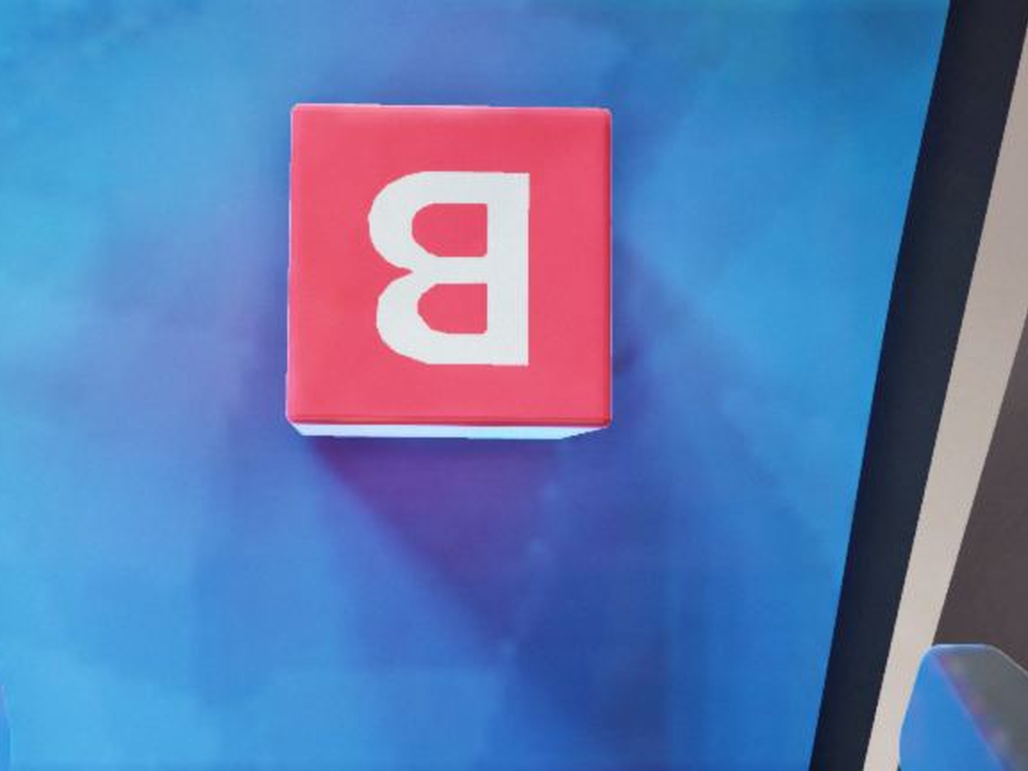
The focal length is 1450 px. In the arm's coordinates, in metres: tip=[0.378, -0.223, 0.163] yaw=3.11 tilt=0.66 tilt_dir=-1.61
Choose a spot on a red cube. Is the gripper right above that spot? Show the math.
Red cube: at (500, 206)
Going straight down, the gripper lands at: (418, 614)
Gap right in the picture ≈ 0.006 m
Gap up in the picture ≈ 0.039 m
Picture right, in the arm's axes = (cos(yaw), sin(yaw)) = (cos(3.11), sin(3.11)) = (-1.000, 0.032)
Picture up, in the arm's axes = (-sin(yaw), cos(yaw)) = (-0.032, -1.000)
Move = gap right · picture right + gap up · picture up = 0.006 · (-1.000, 0.032) + 0.039 · (-0.032, -1.000) = (-0.007, -0.039) m
Target = tip + move = (0.378, -0.223) + (-0.007, -0.039) = (0.371, -0.262) m
Distance to move = √((-0.007)² + (-0.039)²) = 0.040 m
Lined up (within 0.02 m)? 0.040 ≥ 0.02, so no
